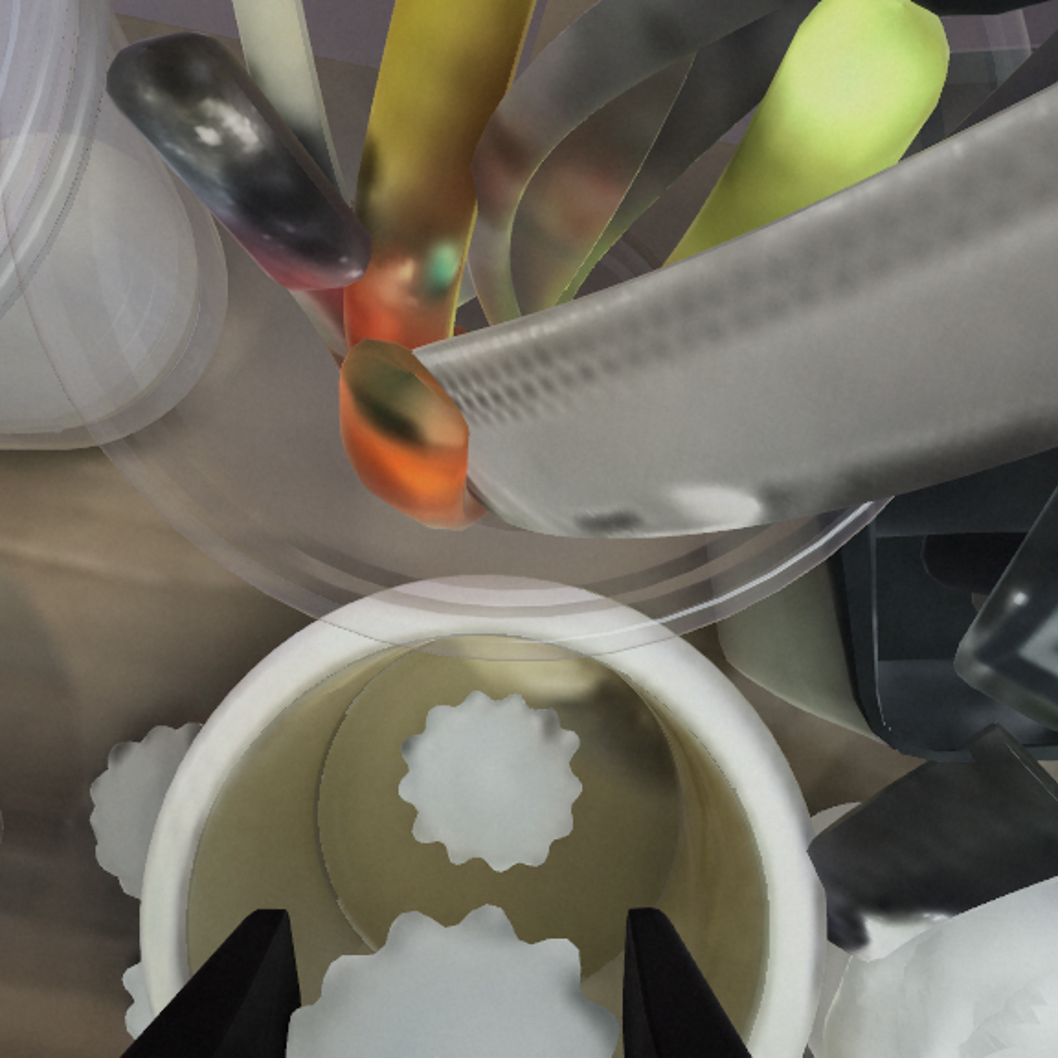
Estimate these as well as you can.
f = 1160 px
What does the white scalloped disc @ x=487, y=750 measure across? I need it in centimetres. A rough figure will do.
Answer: Around 3cm, I'd say.
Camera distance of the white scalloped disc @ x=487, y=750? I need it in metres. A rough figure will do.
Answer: It's 0.20m away.
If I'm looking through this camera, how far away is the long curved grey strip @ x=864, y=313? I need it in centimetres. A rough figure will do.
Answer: It's 8cm away.
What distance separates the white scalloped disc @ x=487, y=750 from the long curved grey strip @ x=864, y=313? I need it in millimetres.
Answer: ~128mm
